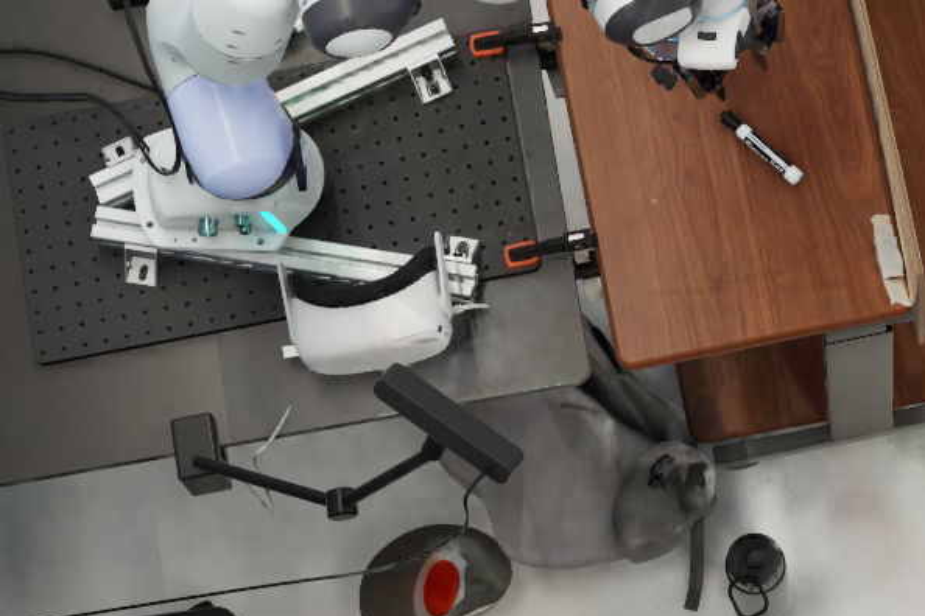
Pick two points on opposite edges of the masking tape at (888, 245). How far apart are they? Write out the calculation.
Real size ~ 7.7 cm
Edge pixels: (878, 214), (893, 276)
Size in the image = sqrt((893 - 878)**2 + (276 - 214)**2) = 64 px
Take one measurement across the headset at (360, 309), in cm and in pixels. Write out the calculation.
Real size ~ 19.0 cm
Edge pixels: (288, 324), (449, 292)
Size in the image = sqrt((449 - 288)**2 + (324 - 292)**2) = 164 px
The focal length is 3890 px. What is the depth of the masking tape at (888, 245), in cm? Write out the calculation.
Depth = focal length * real size / size in the image = 3890 * 7.7 / 64 = 468.0 cm
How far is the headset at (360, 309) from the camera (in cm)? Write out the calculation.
Depth = focal length * real size / size in the image = 3890 * 19.0 / 164 = 450.7 cm
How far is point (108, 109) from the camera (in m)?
4.586
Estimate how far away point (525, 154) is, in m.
4.616
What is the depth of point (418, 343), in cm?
441.9
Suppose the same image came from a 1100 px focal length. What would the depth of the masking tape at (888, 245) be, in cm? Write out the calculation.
Depth = focal length * real size / size in the image = 1100 * 7.7 / 64 = 132.3 cm
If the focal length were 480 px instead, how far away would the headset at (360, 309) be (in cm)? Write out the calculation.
Depth = focal length * real size / size in the image = 480 * 19.0 / 164 = 55.6 cm
